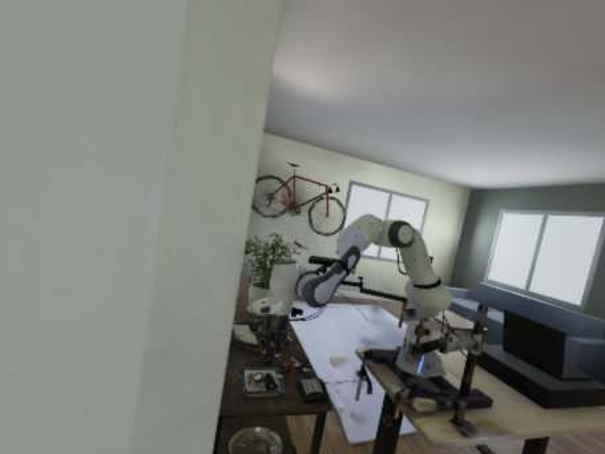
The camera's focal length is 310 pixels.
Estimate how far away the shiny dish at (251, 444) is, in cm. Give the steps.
True span ≈ 20.1 cm
Edges: (229, 448), (281, 448)
Span in pixels = 281 - 229 = 52 px
Distance from the camera = focal length · true span / span in pixels = 310 · 20.1 / 52 = 119.8 cm
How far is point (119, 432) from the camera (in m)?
0.50
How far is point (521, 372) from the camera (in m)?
1.50
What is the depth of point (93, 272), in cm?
45.1
